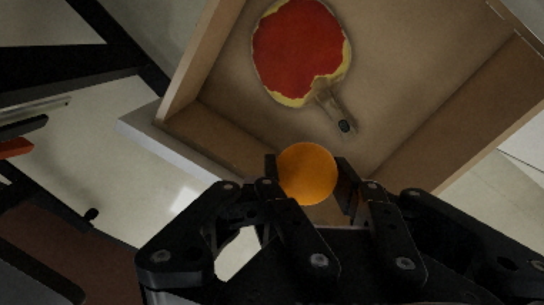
1. ok so the red paddle @ (316, 64) and the spot at pixel (297, 271), which one is further away from the camera in this shot
The red paddle @ (316, 64).
2. i need the depth for the spot at pixel (324, 151)
(Unit: millimeters)
153 millimeters.
3. Which one is less deep in the scene, the spot at pixel (444, 300) or the spot at pixel (212, 204)?
The spot at pixel (444, 300).
4. Out of the spot at pixel (429, 6) and the spot at pixel (454, 282), which one is the farther away?
The spot at pixel (429, 6).
5. For this image, determine the depth of the spot at pixel (310, 194). (Unit: millimeters)
146 millimeters.
6. The red paddle @ (316, 64) from the spot at pixel (212, 204), distance? (Unit: millimeters)
388 millimeters.
7. Straight-line distance, the spot at pixel (444, 300) to the spot at pixel (324, 151)? (Unit: millimeters)
94 millimeters.
8. Not the pixel distance, the real one: how far is the spot at pixel (310, 194) from the spot at pixel (454, 282)? (Unit: millimeters)
78 millimeters.
